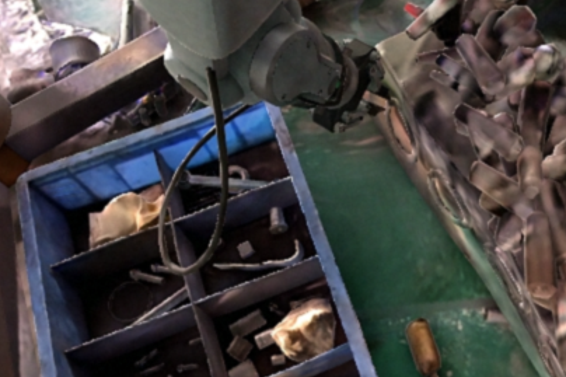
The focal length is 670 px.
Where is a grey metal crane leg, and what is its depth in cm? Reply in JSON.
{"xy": [79, 111], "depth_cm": 85.0}
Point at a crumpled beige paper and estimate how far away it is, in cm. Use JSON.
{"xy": [308, 332], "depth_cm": 70.3}
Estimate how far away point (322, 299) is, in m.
0.749
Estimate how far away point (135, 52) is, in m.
0.860
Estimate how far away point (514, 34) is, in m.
0.631
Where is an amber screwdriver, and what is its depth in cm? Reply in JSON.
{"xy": [428, 356], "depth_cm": 71.5}
